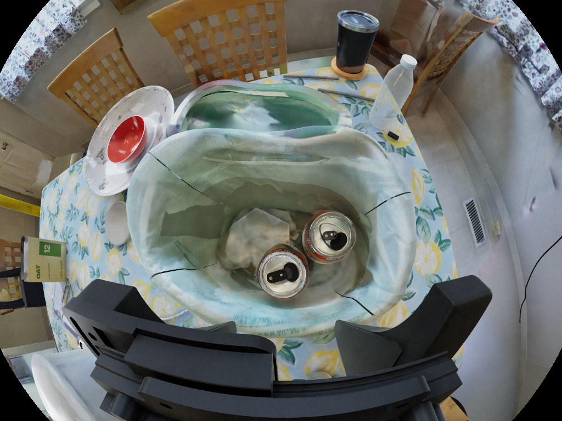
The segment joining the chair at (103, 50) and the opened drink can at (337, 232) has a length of 100 centimeters.
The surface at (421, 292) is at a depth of 35 centimeters.
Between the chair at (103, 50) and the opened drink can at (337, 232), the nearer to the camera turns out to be the opened drink can.
